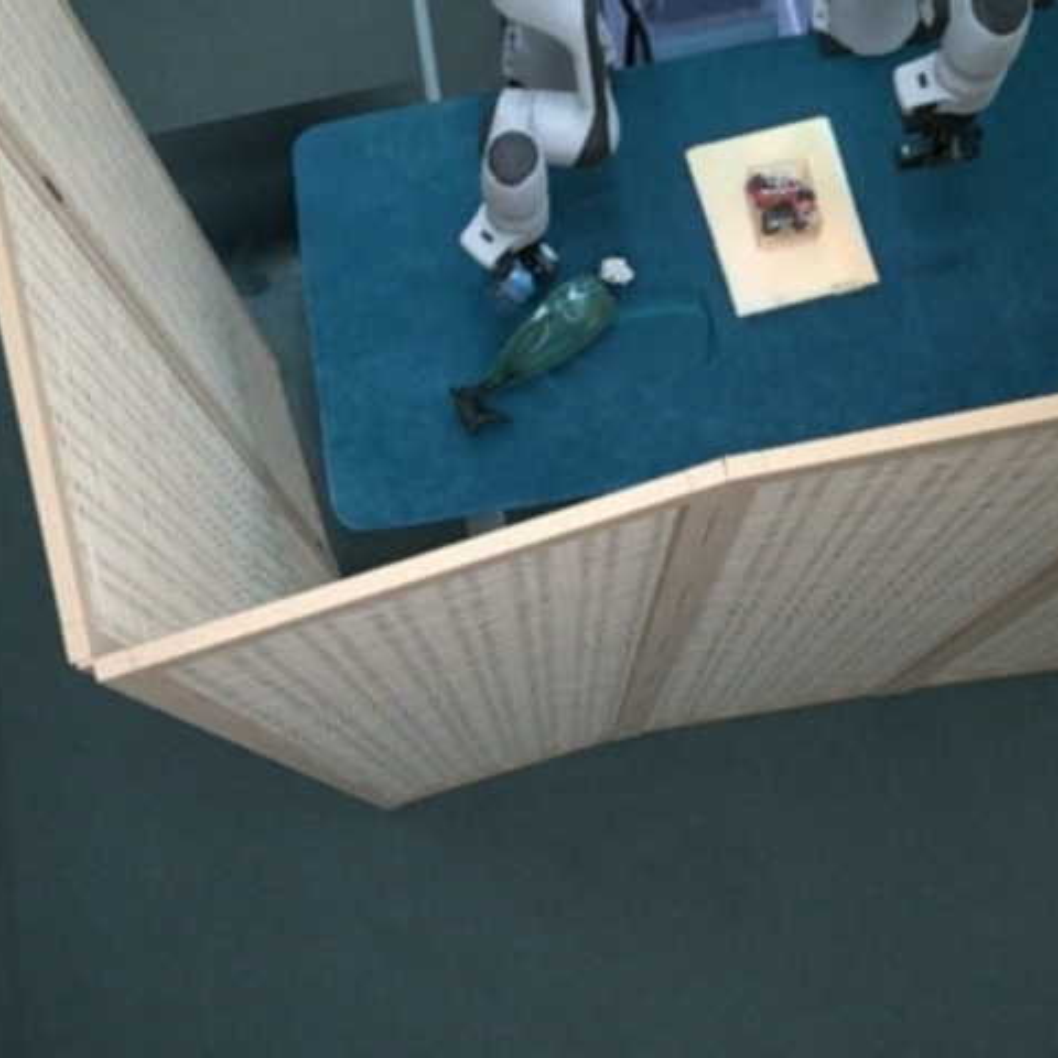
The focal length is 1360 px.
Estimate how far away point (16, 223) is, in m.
1.22
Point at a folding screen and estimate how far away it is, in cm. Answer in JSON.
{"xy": [272, 655], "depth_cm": 117.7}
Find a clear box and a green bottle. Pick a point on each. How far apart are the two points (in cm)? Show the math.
Clear box: pixel (776, 197), depth ≈ 204.4 cm
Green bottle: pixel (583, 314), depth ≈ 203.3 cm
Difference in the image plane ≈ 34.2 cm
Depth difference = 204.4 - 203.3 = 1.1 cm
Distance = √(difference in the image plane² + depth difference²) = √(34.2² + 1.1²) = 34.2 cm
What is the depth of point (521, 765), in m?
2.60
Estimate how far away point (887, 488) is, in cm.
116.2
